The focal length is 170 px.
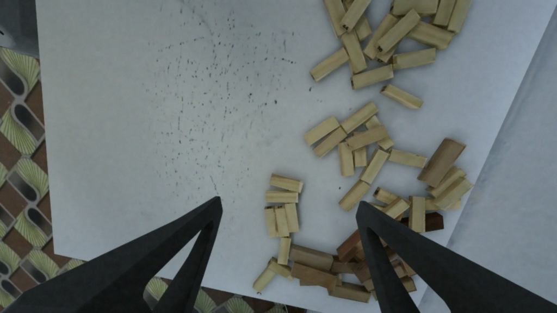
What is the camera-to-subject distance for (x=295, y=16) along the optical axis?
229 mm

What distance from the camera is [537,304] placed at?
4.1 cm

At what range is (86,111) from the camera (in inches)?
10.75

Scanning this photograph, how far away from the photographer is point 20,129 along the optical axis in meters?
0.860

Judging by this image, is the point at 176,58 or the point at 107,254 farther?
the point at 176,58

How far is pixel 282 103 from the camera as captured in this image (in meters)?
0.252

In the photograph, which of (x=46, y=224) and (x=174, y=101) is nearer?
(x=174, y=101)

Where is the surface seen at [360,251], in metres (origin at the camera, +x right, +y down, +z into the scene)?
(0.131, 0.151, 0.279)

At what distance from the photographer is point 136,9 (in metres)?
0.240

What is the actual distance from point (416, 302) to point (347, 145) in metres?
0.314

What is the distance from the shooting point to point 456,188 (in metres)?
0.242

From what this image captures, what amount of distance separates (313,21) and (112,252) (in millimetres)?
288

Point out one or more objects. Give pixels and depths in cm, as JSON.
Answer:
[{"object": "brown block", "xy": [325, 277], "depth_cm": 27.9}, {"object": "light block", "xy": [320, 71], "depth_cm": 23.2}]

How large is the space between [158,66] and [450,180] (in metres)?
0.450

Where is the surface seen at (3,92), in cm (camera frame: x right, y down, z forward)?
(-129.8, -30.2, 82.6)

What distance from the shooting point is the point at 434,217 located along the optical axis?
0.854ft

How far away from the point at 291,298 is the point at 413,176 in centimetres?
29.8

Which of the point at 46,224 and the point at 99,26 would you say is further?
the point at 46,224
